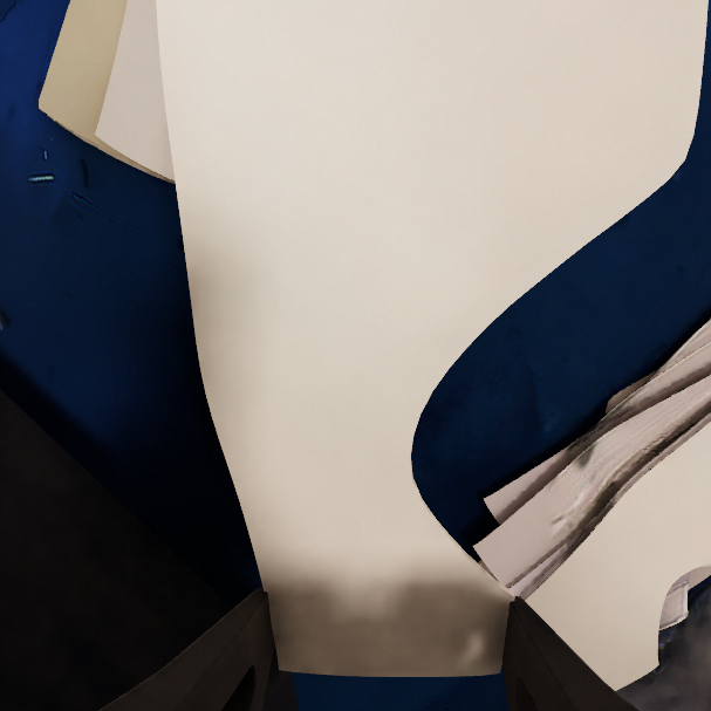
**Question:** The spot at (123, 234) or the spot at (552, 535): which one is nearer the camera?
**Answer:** spot at (552, 535)

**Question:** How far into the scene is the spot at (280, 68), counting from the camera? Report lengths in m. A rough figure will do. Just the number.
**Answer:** 0.07

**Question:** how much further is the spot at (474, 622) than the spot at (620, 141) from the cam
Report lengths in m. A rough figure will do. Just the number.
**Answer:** 0.03

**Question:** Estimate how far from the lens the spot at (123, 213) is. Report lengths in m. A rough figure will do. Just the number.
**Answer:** 0.27

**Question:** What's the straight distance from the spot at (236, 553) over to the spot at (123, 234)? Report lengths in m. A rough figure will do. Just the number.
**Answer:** 0.17

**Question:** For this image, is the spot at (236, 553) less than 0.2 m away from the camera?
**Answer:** no

